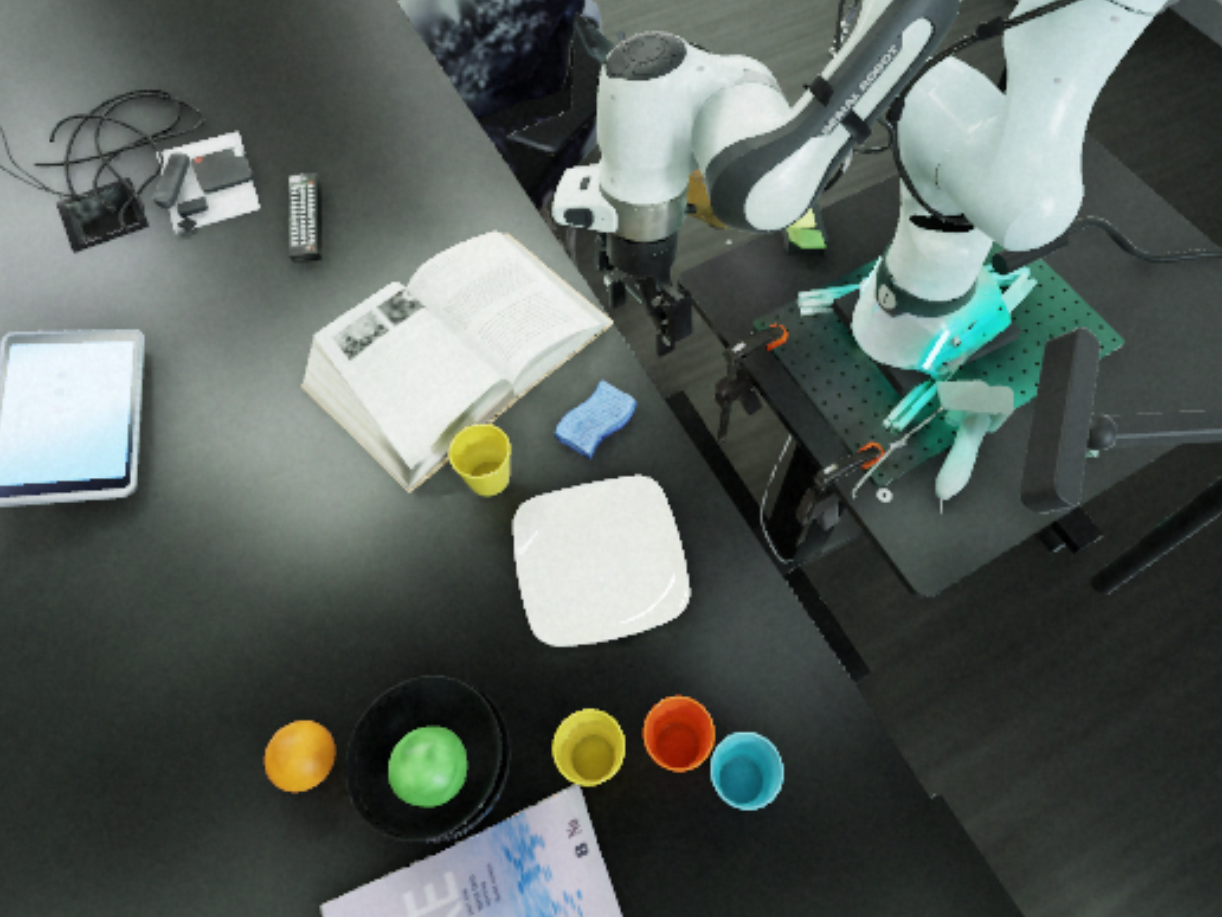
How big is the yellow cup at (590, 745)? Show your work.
Real size ≈ 7.8 cm
Opposite edges: (562, 774), (615, 721)
Size in the image = √((615 - 562)² + (774 - 721)²) = 75 px
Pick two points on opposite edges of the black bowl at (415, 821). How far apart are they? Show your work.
Real size ≈ 16.5 cm
Opposite edges: (346, 758), (502, 758)
Size in the image = 502 - 346 = 156 px
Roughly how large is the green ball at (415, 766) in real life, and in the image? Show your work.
Real size ≈ 7.9 cm
Opposite edges: (388, 766), (465, 766)
Size in the image = 465 - 388 = 77 px
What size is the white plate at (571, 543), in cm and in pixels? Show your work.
Real size ≈ 21.2 cm
Opposite edges: (519, 577), (681, 545)
Size in the image = √((681 - 519)² + (577 - 545)²) = 165 px
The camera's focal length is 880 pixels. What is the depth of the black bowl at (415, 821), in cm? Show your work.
Depth = focal length · real size / size in the image = 880 · 16.5 / 156 = 93.1 cm
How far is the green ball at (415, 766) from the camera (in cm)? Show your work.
Depth = focal length · real size / size in the image = 880 · 7.9 / 77 = 90.3 cm
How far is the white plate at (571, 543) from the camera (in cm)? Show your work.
Depth = focal length · real size / size in the image = 880 · 21.2 / 165 = 113.1 cm
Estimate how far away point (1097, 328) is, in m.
1.295
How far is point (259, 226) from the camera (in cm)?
142.4
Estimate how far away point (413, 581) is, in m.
1.132
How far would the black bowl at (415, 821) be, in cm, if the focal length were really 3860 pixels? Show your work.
Depth = focal length · real size / size in the image = 3860 · 16.5 / 156 = 408.3 cm
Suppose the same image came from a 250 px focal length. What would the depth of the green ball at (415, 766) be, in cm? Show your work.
Depth = focal length · real size / size in the image = 250 · 7.9 / 77 = 25.6 cm
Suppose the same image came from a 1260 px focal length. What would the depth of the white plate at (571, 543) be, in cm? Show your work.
Depth = focal length · real size / size in the image = 1260 · 21.2 / 165 = 161.9 cm
